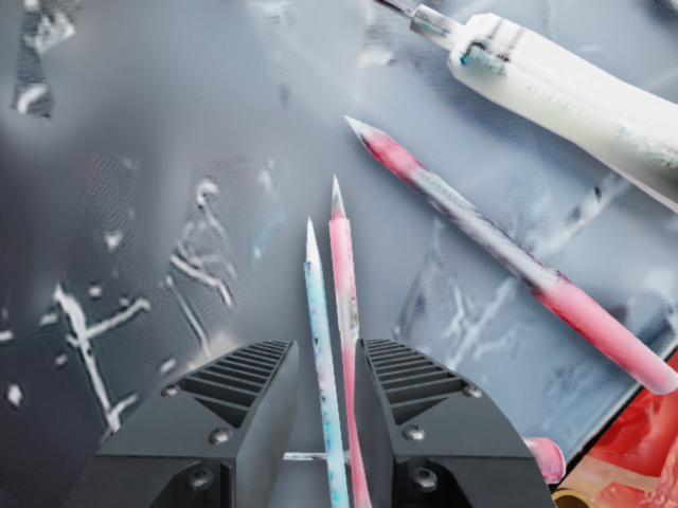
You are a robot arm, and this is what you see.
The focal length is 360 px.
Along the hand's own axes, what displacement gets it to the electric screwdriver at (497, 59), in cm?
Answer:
6.2 cm to the right, 10.7 cm up and 2.5 cm forward
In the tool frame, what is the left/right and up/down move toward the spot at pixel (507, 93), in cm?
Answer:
6.8 cm to the right and 9.7 cm up
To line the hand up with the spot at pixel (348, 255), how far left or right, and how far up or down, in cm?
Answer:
0.8 cm to the right and 3.5 cm up
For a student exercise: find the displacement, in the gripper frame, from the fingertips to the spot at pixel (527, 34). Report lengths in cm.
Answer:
7.2 cm to the right, 11.6 cm up and 2.5 cm forward
